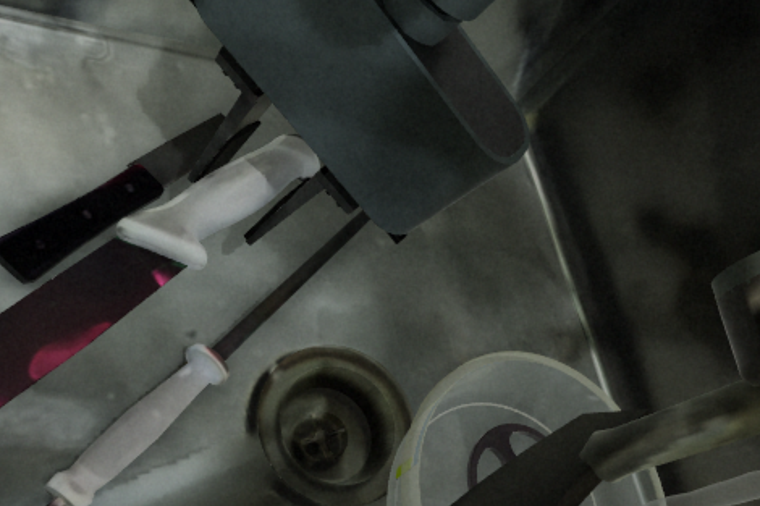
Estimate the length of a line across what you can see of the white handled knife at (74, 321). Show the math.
Real span ≈ 3.9 cm
Opposite edges: (46, 282), (90, 344)
Span in the image = √((90 - 46)² + (344 - 282)²) = 76 px
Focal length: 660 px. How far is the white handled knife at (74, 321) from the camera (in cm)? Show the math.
Depth = focal length · real span / span in the image = 660 · 3.9 / 76 = 33.9 cm
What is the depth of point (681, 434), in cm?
20.8
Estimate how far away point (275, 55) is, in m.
0.308
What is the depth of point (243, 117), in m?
0.351
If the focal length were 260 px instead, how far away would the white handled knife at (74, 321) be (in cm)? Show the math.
Depth = focal length · real span / span in the image = 260 · 3.9 / 76 = 13.3 cm
